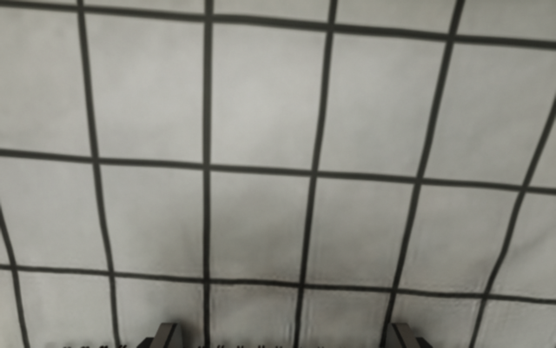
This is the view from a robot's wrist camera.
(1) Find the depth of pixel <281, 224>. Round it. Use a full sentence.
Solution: The range from the camera to pixel <281, 224> is 13 cm.
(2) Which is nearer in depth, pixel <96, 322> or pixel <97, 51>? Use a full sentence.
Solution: Comparing pixel <96, 322> with pixel <97, 51>, the nearer to the camera is pixel <97, 51>.
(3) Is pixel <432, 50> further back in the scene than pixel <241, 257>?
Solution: No.
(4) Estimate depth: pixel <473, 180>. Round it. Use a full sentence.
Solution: From where the picture was taken, pixel <473, 180> is about 12 cm away.
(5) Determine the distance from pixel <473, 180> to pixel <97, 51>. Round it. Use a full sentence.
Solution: The vector from pixel <473, 180> to pixel <97, 51> has a length of 13 cm.
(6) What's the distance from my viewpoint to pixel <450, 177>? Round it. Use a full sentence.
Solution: Pixel <450, 177> has a depth from the camera of 12 cm.
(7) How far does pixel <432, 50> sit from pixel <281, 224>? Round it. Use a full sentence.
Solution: The estimated distance from pixel <432, 50> to pixel <281, 224> is 8 cm.
